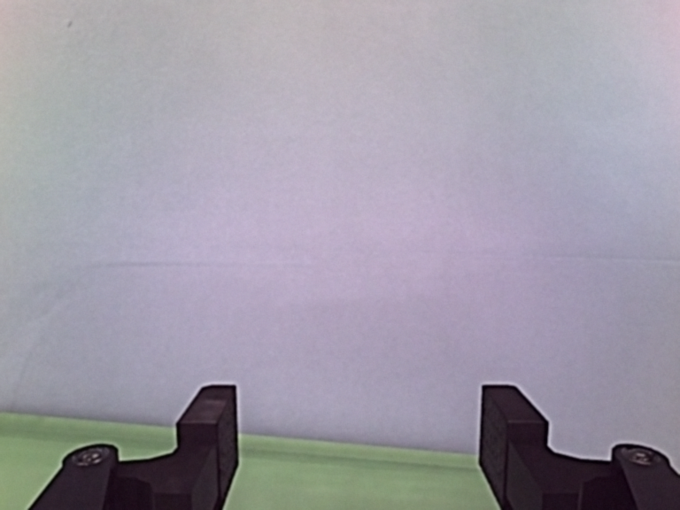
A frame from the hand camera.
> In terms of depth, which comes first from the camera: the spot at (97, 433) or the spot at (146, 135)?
The spot at (97, 433).
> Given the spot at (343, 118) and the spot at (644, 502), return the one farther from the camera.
The spot at (343, 118).
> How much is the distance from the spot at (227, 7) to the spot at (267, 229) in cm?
14.3 cm.
